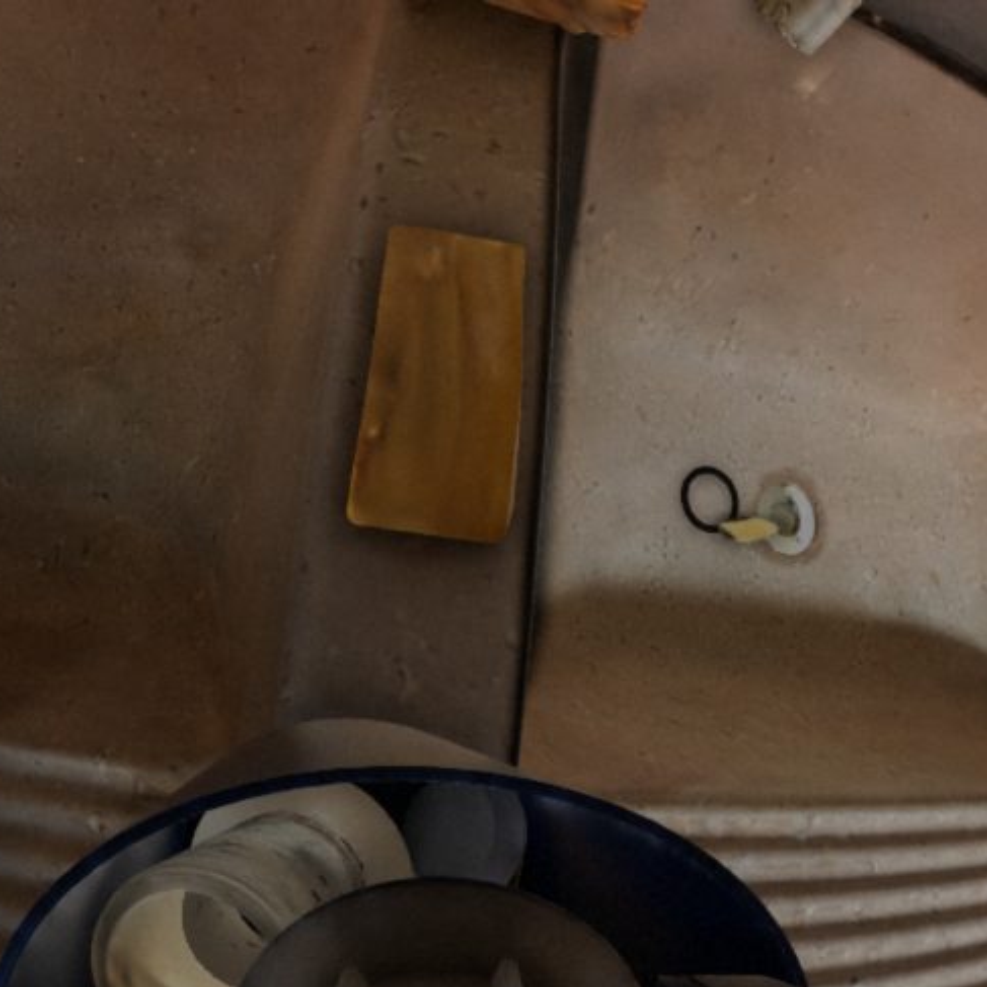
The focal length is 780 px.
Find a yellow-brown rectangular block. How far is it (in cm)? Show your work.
Pixel: (444, 305)
Endpoints: (369, 373), (520, 395)
Span in the image = sqrt((520 - 369)**2 + (395 - 373)**2) = 153 px
Real span ~ 4.4 cm
Distance = focal length * real span / span in the image = 780 * 4.4 / 153 = 22.4 cm
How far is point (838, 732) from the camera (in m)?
0.482
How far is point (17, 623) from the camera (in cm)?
43.4
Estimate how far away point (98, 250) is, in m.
0.476
